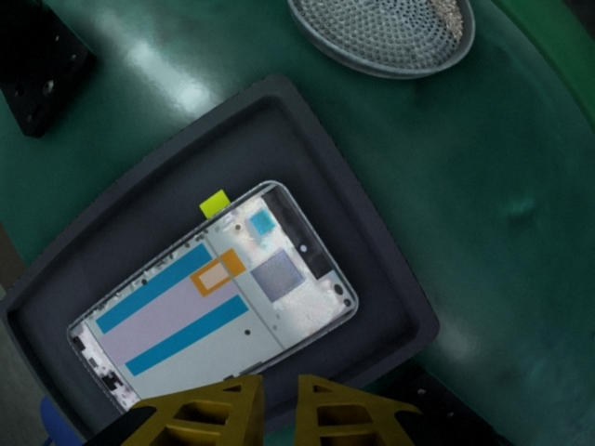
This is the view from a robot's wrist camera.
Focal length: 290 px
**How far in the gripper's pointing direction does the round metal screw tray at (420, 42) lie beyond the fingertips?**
roughly 9.6 cm

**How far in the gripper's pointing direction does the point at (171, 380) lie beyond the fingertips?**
roughly 4.7 cm

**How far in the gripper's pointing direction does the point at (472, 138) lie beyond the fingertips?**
roughly 9.0 cm

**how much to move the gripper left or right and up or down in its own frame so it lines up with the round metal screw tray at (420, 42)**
7.6 cm to the right, 13.3 cm up

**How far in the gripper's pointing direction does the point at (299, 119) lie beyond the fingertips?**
roughly 7.4 cm

